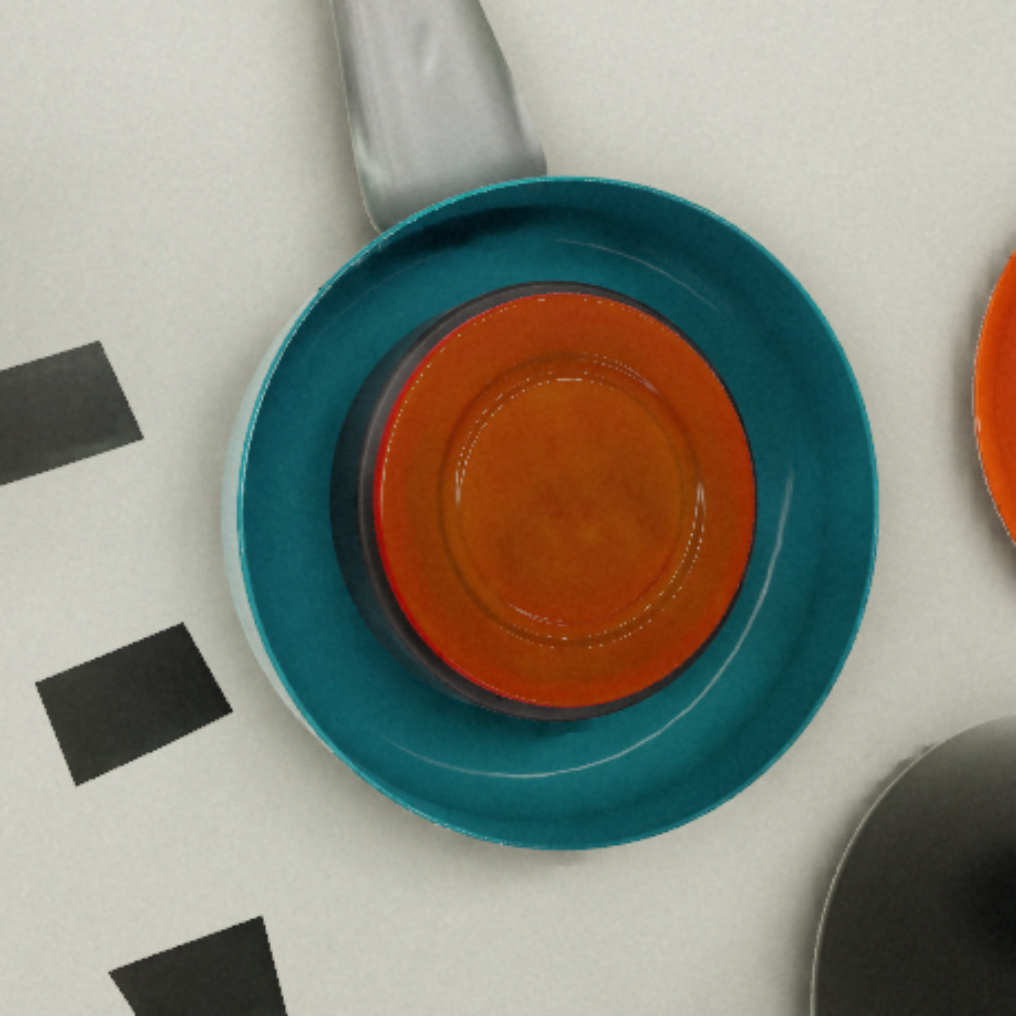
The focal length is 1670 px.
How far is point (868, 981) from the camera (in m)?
0.281
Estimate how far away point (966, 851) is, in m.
0.273
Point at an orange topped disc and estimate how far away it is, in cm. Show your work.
Location: (607, 538)
Edge pixels: (544, 281), (544, 721)
Size in the image = 721 - 281 = 440 px
True size ≈ 7.3 cm
Distance = focal length · true size / size in the image = 1670 · 7.3 / 440 = 27.7 cm
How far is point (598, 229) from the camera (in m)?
0.302
